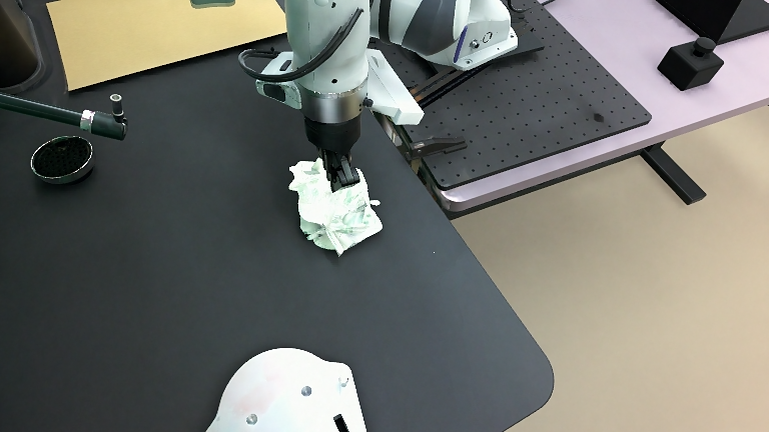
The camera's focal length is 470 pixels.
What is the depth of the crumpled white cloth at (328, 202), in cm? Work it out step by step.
Physical size ≈ 11.8 cm
Endpoints: (300, 220), (365, 181)
Size in the image = √((365 - 300)² + (220 - 181)²) = 76 px
Distance = focal length · physical size / size in the image = 470 · 11.8 / 76 = 73.0 cm
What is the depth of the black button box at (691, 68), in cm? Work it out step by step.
Physical size ≈ 9.2 cm
Endpoints: (683, 44), (697, 86)
Size in the image = √((697 - 683)² + (86 - 44)²) = 44 px
Distance = focal length · physical size / size in the image = 470 · 9.2 / 44 = 98.3 cm
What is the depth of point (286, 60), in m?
0.57
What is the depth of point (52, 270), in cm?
68.0
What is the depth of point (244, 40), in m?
0.97
